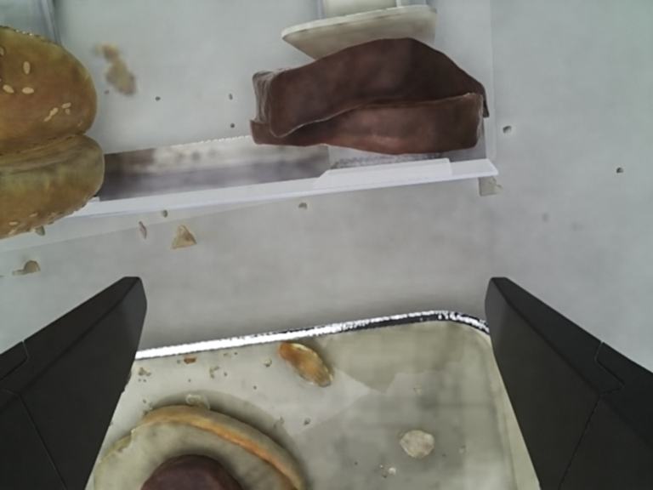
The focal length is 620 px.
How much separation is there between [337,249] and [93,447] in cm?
12.1

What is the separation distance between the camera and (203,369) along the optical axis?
25.0 cm

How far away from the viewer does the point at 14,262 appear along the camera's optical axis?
0.254 metres

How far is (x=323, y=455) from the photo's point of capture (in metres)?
0.251

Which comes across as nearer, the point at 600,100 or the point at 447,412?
the point at 600,100

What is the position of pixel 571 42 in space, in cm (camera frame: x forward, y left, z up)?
(20.1, -8.0, 6.6)

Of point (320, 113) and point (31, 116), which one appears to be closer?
point (320, 113)

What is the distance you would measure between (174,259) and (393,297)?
0.283 ft

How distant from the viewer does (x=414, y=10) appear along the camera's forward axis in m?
0.145

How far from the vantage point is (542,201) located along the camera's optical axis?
0.706ft

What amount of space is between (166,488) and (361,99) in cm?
16.8

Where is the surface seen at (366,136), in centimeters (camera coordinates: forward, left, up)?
(16.2, -1.1, 2.8)

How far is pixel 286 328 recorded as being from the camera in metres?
0.242

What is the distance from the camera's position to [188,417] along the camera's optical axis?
0.800ft

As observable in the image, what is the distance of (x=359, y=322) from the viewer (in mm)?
209

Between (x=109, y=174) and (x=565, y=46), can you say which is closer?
(x=565, y=46)

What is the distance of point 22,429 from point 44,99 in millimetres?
108

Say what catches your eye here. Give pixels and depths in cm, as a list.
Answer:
- brown meat patty (427,131): 15.6 cm
- bread crumb (421,444): 23.8 cm
